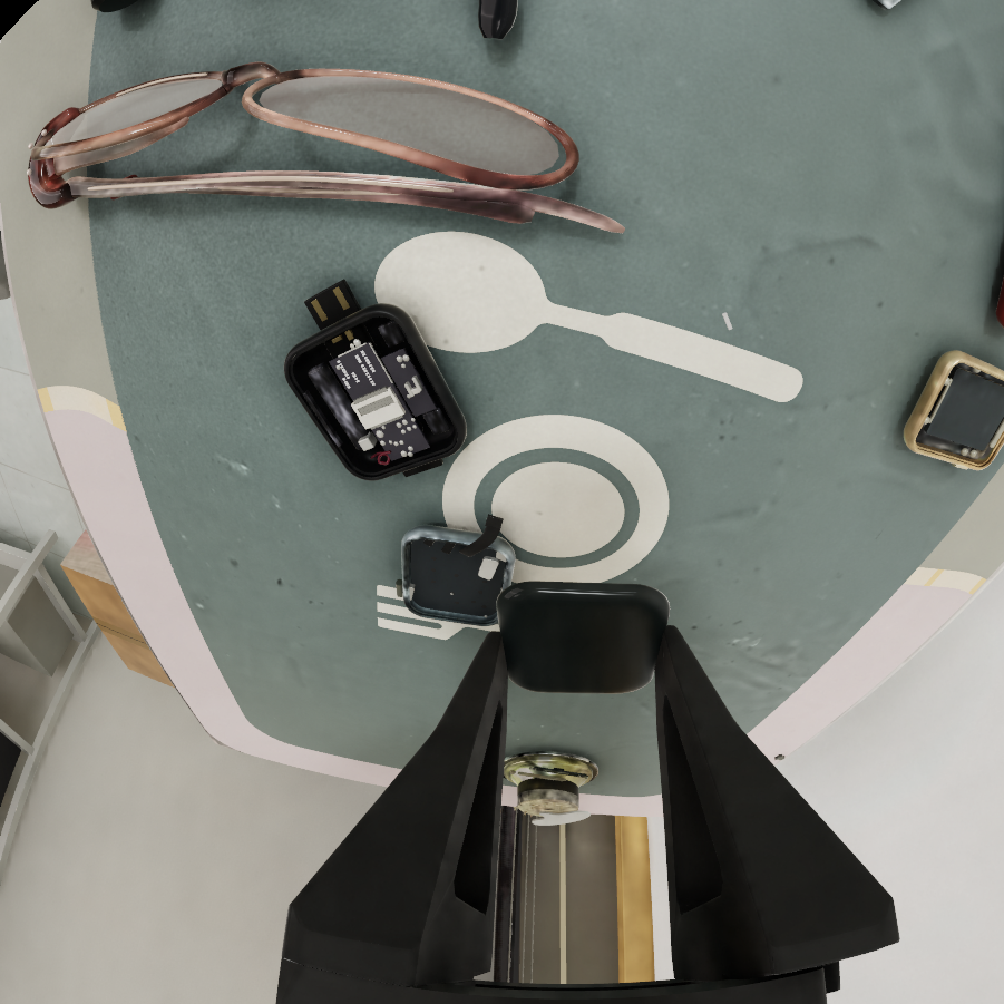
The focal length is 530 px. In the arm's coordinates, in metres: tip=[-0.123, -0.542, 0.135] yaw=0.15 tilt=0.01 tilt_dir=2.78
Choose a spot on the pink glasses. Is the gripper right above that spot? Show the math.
Pink glasses: at (334, 105)
Where the gripper would land: (579, 486)
Error right in the picture ≈ -0.047 m
Error up in the picture ≈ 0.111 m
Picture right, in the arm's axes = (cos(yaw), sin(yaw)) = (cos(0.15), sin(0.15)) = (0.989, 0.149)
Picture up, in the arm's axes = (-sin(yaw), cos(yaw)) = (-0.149, 0.989)
Move = error right × picture right + error up × picture up = -0.047 × (0.989, 0.149) + 0.111 × (-0.149, 0.989) = (-0.063, 0.103) m
Goal = tip + move = (-0.123, -0.542) + (-0.063, 0.103) = (-0.186, -0.439) m
Length of the move = √((-0.063)² + 0.103²) = 0.121 m
Lined up (within 0.02 m)? 0.121 ≥ 0.02, so no
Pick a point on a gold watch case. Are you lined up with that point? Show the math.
Gold watch case: at (963, 427)
Where the gripper would land: (579, 486)
Error right in the picture ≈ 0.120 m
Error up in the picture ≈ 0.036 m
Picture right, in the arm's axes = (cos(yaw), sin(yaw)) = (cos(0.15), sin(0.15)) = (0.989, 0.149)
Picture up, in the arm's axes = (-sin(yaw), cos(yaw)) = (-0.149, 0.989)
Move = error right × picture right + error up × picture up = 0.120 × (0.989, 0.149) + 0.036 × (-0.149, 0.989) = (0.113, 0.053) m
Goal = tip + move = (-0.123, -0.542) + (0.113, 0.053) = (-0.010, -0.489) m
Length of the move = √(0.113² + 0.053²) = 0.125 m
Lined up (within 0.02 m)? 0.125 ≥ 0.02, so no
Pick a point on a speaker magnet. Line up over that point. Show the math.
Speaker magnet: at (527, 771)
Where the gripper would land: (579, 486)
Error right in the picture ≈ -0.028 m
Error up in the picture ≈ -0.208 m
Picture right, in the arm's axes = (cos(yaw), sin(yaw)) = (cos(0.15), sin(0.15)) = (0.989, 0.149)
Picture up, in the arm's axes = (-sin(yaw), cos(yaw)) = (-0.149, 0.989)
Move = error right × picture right + error up × picture up = -0.028 × (0.989, 0.149) + (-0.208) × (-0.149, 0.989) = (0.003, -0.210) m
Goal = tip + move = (-0.123, -0.542) + (0.003, -0.210) = (-0.120, -0.752) m
Length of the move = √(0.003² + (-0.210)²) = 0.210 m
Lined up before the move (within 0.02 m)? 0.210 ≥ 0.02, so no
